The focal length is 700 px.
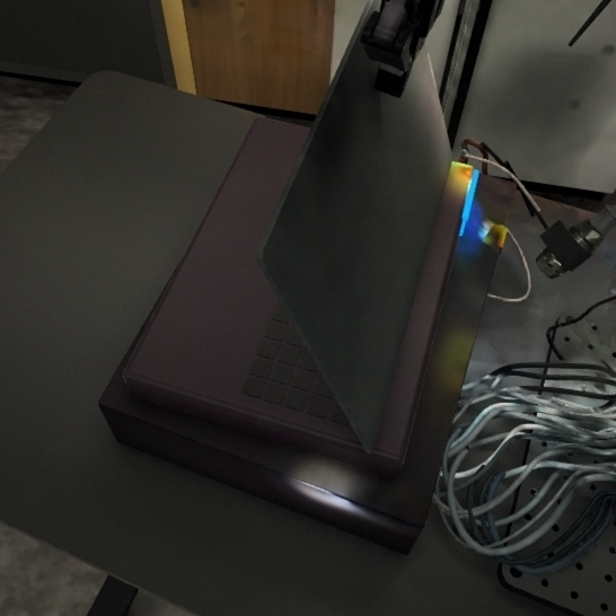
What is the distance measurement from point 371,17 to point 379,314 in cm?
22.7

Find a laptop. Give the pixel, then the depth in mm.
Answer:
[286,278], 408 mm

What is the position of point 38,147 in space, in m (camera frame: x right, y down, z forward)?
(-0.357, -0.213, 0.912)

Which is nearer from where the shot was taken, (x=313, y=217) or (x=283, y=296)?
(x=283, y=296)

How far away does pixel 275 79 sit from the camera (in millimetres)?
2122

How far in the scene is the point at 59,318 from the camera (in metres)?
0.770

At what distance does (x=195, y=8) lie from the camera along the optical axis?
196.5cm

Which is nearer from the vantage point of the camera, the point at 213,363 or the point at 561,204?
the point at 213,363

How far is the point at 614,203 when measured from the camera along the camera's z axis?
2151 millimetres

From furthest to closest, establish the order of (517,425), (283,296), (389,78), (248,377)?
(517,425)
(248,377)
(389,78)
(283,296)

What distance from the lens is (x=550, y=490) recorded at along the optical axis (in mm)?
667

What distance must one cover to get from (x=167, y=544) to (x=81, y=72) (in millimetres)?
1965

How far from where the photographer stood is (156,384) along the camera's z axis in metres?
0.584

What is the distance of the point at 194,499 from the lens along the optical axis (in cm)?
66.7

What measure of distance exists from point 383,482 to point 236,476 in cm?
13.9

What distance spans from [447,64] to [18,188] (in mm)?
1246

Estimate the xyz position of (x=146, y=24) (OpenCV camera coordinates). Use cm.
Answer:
(-47.5, -83.3, 201.5)

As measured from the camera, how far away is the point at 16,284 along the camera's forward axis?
2.602 ft
